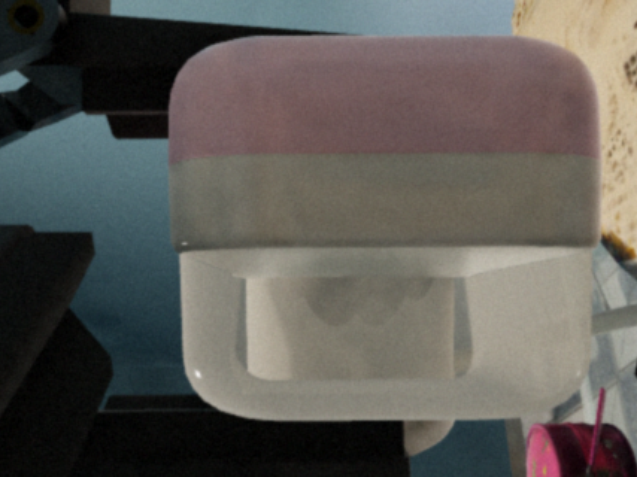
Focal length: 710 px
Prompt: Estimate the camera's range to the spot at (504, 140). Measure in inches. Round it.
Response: 3 in

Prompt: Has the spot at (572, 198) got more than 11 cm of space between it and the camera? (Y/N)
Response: N

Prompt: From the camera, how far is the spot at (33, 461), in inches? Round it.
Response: 3 in

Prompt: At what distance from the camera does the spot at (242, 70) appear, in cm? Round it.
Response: 8 cm

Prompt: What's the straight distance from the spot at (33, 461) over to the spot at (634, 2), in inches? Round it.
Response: 17 in

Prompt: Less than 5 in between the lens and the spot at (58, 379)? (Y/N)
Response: Y

